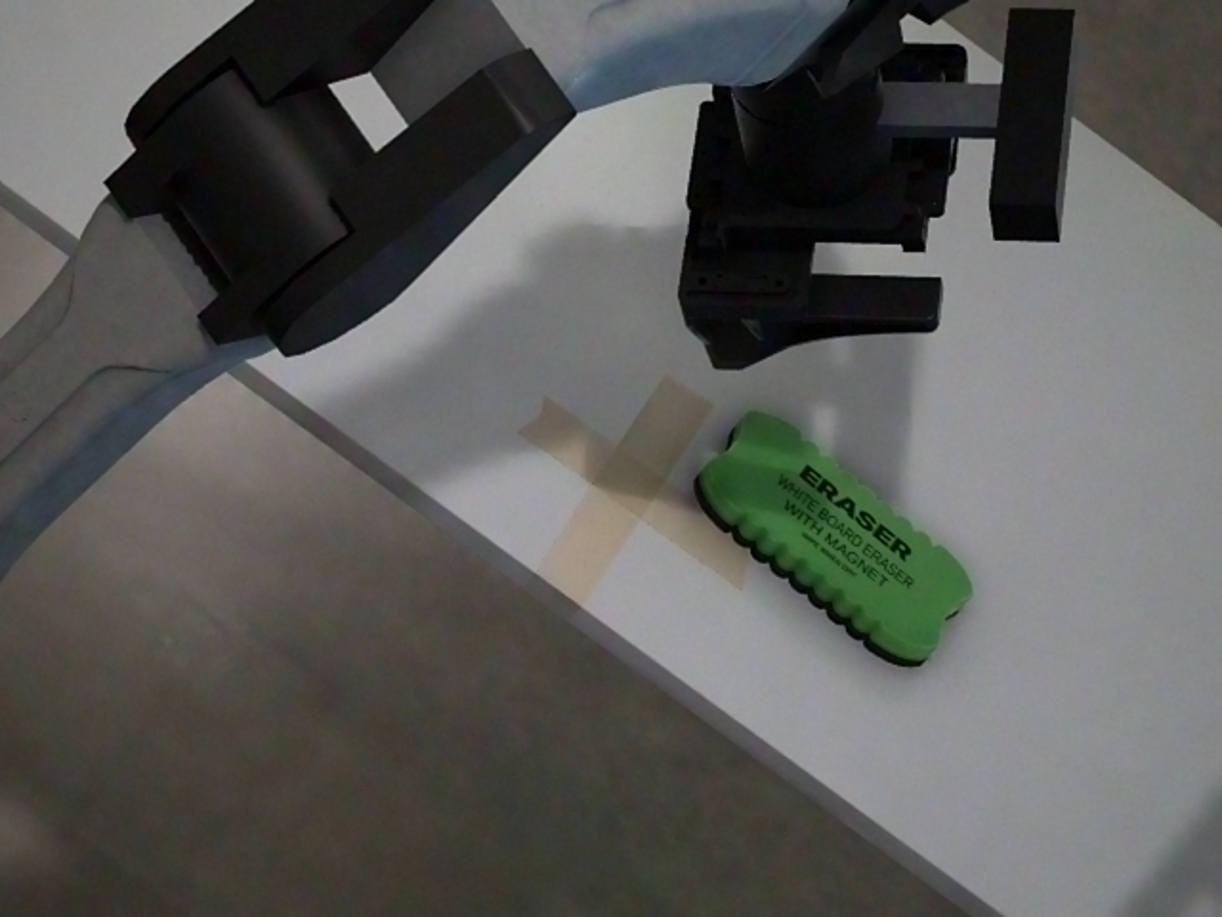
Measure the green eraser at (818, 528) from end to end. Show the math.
Physical span ≈ 12.0 cm
Edges: (725, 453), (942, 628)
Apparent span = sqrt((942 - 725)^2 + (628 - 453)^2) = 279 px
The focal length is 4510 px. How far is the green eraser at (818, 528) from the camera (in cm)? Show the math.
Distance from the camera = focal length * physical span / apparent span = 4510 * 12.0 / 279 = 194.0 cm
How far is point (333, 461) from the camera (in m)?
2.77
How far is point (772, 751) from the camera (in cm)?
190.5
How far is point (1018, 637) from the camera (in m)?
1.98
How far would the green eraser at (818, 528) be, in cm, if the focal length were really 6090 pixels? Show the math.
Distance from the camera = focal length * physical span / apparent span = 6090 * 12.0 / 279 = 261.9 cm
